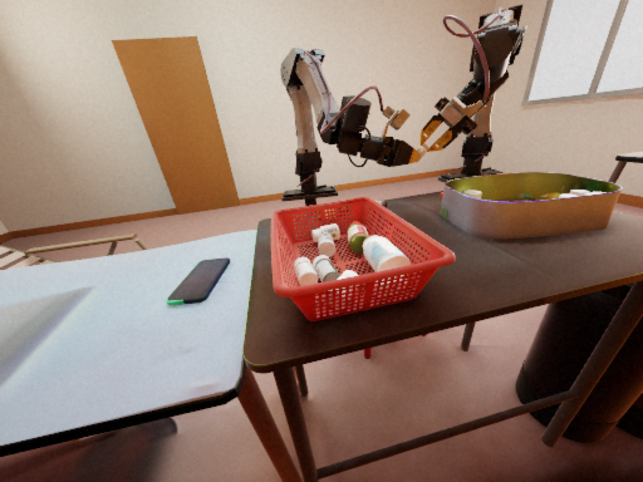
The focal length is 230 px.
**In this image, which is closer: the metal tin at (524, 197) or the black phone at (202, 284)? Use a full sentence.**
When the metal tin at (524, 197) and the black phone at (202, 284) are compared by distance to the camera, the closer is the black phone.

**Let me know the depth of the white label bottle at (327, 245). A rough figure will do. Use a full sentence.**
The photo places the white label bottle at (327, 245) at a depth of 0.44 m.

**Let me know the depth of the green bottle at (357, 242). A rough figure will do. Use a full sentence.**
The distance between the lens and the green bottle at (357, 242) is 0.44 m.

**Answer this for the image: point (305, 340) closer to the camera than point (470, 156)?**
Yes.

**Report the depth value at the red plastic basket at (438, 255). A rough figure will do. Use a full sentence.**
The red plastic basket at (438, 255) is at a depth of 0.31 m.

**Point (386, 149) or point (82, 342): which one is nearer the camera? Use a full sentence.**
When point (386, 149) and point (82, 342) are compared by distance to the camera, the closer is point (82, 342).

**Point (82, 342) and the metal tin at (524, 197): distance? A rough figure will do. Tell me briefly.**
Straight-line distance, point (82, 342) to the metal tin at (524, 197): 1.00 m.

